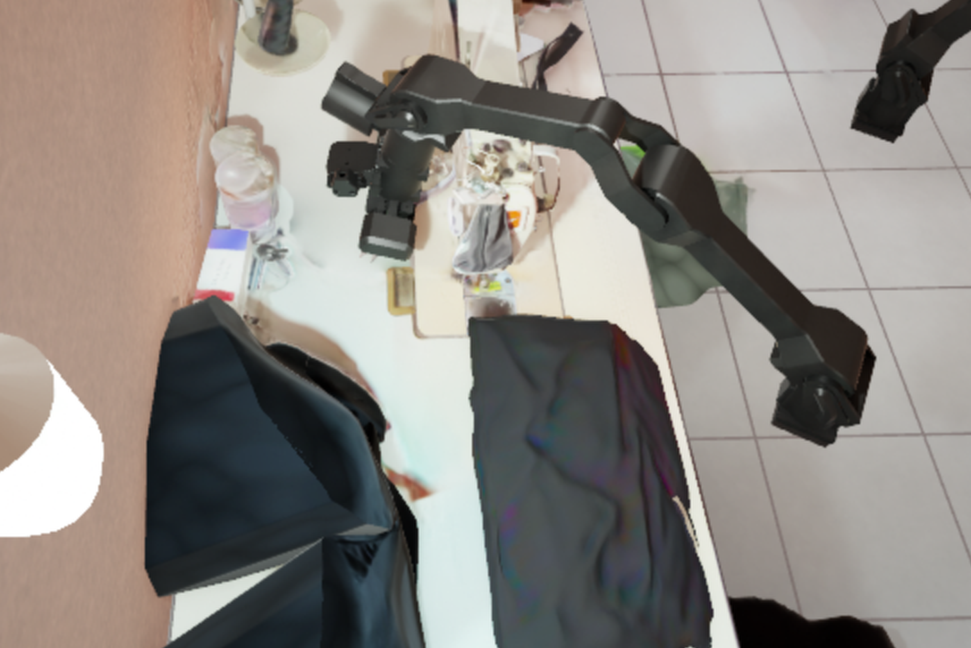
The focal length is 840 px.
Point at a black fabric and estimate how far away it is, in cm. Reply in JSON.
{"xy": [585, 387], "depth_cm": 92.6}
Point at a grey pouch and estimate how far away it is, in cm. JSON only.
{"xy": [483, 237], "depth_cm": 85.6}
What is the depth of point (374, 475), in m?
0.740
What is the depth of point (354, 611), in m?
0.679
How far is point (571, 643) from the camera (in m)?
0.780
